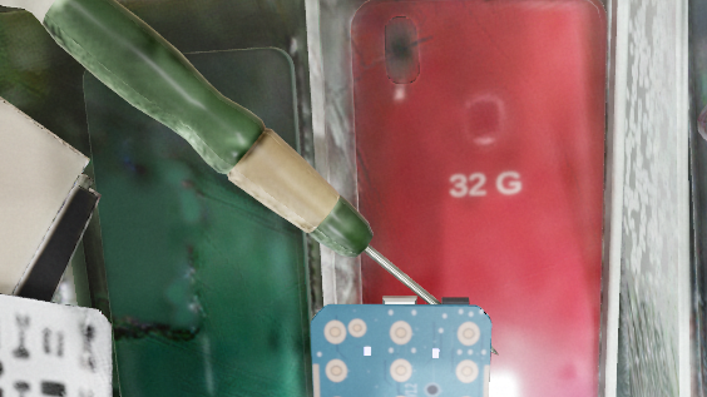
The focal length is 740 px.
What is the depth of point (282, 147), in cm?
15.2
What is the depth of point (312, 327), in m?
0.164
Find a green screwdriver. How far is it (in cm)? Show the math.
Position in the image: (212, 114)
Opposite edges: (198, 153), (239, 104)
Size in pixels = √((239 − 198)² + (153 − 104)²) = 64 px
True size ≈ 1.3 cm
Distance = focal length × true size ÷ size in pixels = 740 × 1.3 ÷ 64 = 15.0 cm
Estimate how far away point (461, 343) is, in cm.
16.5
